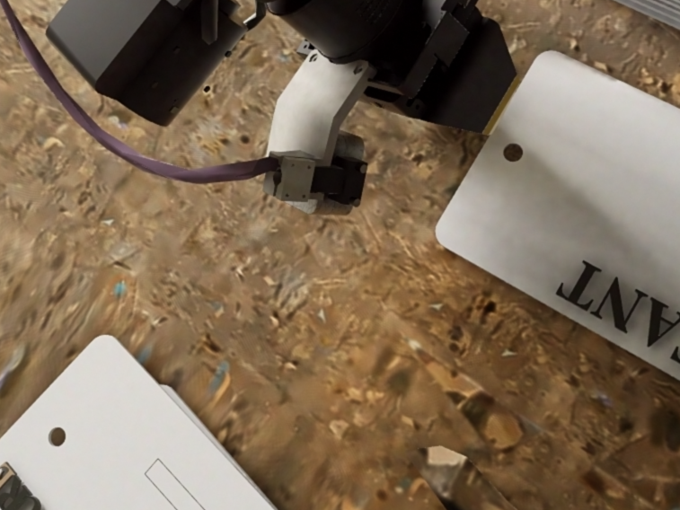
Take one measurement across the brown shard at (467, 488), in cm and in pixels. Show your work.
True span ≈ 2.6 cm
Endpoints: (446, 509), (483, 474)
Span in the image = √((483 − 446)² + (509 − 474)²) = 51 px
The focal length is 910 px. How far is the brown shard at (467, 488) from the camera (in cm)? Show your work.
Distance from the camera = focal length × true span ÷ span in the image = 910 × 2.6 ÷ 51 = 46.4 cm
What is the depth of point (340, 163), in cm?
43.8
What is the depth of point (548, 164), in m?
0.50
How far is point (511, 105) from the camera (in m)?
0.51
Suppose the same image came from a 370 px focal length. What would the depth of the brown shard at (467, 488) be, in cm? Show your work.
Distance from the camera = focal length × true span ÷ span in the image = 370 × 2.6 ÷ 51 = 18.9 cm
